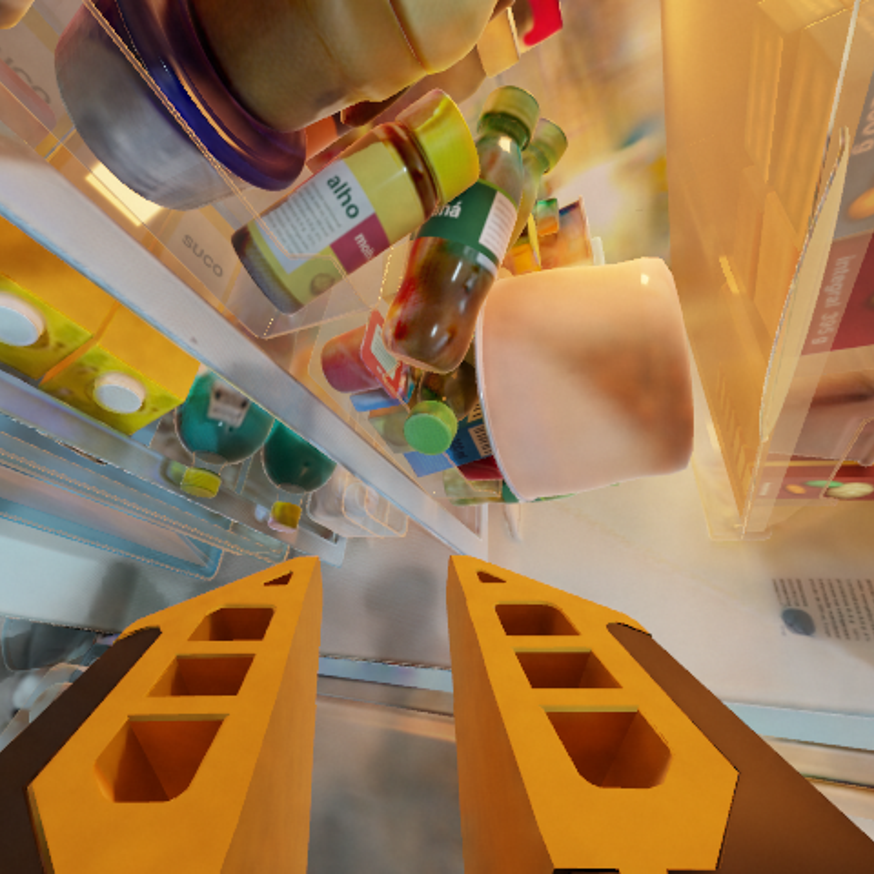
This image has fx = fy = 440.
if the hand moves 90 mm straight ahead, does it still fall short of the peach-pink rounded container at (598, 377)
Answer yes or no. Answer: Yes.
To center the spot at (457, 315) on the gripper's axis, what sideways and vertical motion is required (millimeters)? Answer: Right 40 mm, then up 11 mm.
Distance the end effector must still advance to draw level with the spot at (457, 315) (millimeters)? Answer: 167 mm.
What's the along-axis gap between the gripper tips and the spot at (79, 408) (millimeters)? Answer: 239 mm.
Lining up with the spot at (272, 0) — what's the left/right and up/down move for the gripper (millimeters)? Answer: Left 34 mm, then up 121 mm.
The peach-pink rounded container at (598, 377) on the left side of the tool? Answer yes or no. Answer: No.
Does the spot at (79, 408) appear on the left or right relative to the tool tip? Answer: Left.
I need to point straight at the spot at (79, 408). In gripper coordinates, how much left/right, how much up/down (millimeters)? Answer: Left 237 mm, then down 80 mm.
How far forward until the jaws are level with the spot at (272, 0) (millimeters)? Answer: 114 mm.
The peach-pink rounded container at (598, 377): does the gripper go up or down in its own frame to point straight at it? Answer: Down.
